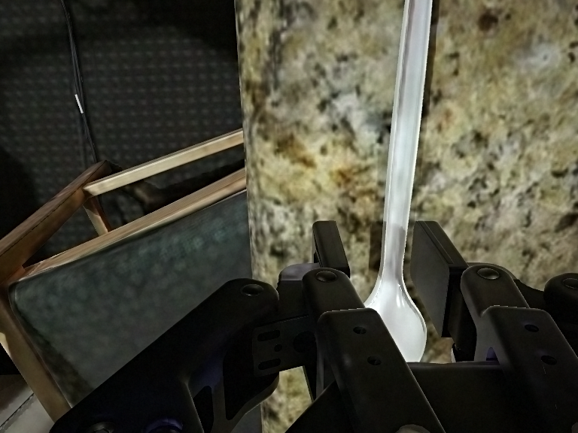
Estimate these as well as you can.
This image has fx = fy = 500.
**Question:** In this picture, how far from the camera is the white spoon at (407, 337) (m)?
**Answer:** about 0.203 metres

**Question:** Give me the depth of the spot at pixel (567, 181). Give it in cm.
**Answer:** about 19.2 centimetres

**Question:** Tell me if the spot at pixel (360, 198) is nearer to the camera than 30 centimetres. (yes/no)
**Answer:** yes

